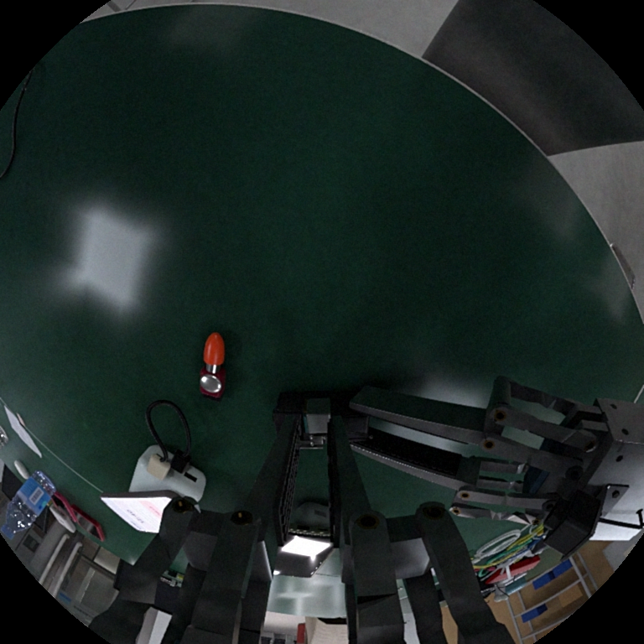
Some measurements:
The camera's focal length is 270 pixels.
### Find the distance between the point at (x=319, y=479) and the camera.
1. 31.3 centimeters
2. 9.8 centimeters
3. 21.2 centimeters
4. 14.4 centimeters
3. 21.2 centimeters

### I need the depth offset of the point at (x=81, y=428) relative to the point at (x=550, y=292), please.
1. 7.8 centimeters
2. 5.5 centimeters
2. 5.5 centimeters

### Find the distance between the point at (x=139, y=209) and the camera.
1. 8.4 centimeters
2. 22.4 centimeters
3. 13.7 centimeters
3. 13.7 centimeters

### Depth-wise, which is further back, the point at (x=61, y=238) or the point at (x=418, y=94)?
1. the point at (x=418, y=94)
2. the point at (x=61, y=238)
2. the point at (x=61, y=238)

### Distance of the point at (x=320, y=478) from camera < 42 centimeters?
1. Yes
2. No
1. Yes

